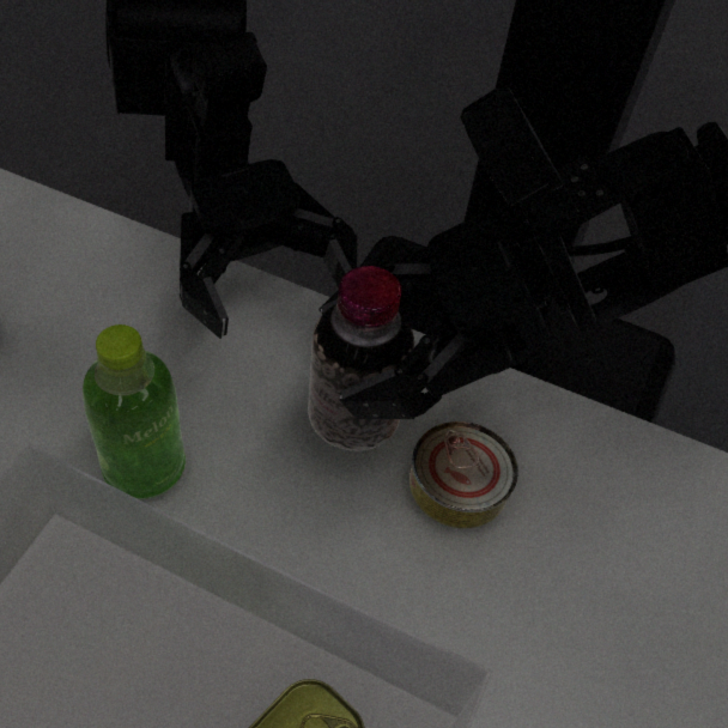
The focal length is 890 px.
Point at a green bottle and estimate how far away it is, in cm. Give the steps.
Pixel: (127, 412)
Edge pixels: (91, 433), (179, 419)
Span in pixels = √((179 - 91)² + (433 - 419)²) = 89 px
Real span ≈ 6.2 cm
Distance from the camera = focal length · real span / span in pixels = 890 · 6.2 / 89 = 62.0 cm
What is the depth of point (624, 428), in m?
0.72
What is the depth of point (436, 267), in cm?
54.6
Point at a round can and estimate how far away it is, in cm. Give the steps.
Pixel: (484, 478)
Edge pixels: (413, 450), (508, 498)
Span in pixels = √((508 - 413)² + (498 - 450)²) = 106 px
Real span ≈ 7.7 cm
Distance from the camera = focal length · real span / span in pixels = 890 · 7.7 / 106 = 64.7 cm
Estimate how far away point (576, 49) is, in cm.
96.5
